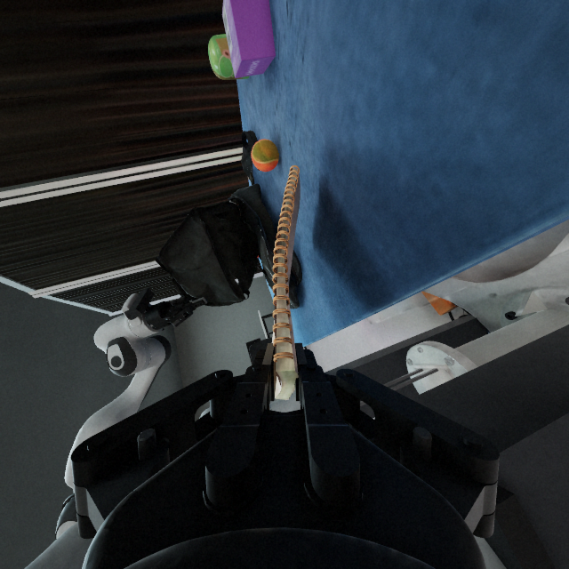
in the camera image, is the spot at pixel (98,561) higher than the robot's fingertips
No

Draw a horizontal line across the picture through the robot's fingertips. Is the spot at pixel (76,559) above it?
No

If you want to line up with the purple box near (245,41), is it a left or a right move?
Left

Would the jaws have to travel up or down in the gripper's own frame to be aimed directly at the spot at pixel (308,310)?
Down

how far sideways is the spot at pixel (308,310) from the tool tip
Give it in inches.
2.0 inches to the right

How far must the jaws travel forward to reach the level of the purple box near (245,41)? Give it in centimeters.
Approx. 11.8 centimeters

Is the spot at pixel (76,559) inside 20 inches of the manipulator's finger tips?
Yes

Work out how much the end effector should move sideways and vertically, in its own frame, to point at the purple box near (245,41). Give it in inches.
1.8 inches to the left / 12.9 inches up

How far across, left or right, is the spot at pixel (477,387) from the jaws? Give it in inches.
9.2 inches to the right

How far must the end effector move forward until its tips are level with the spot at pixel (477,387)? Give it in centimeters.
Approx. 9.7 centimeters

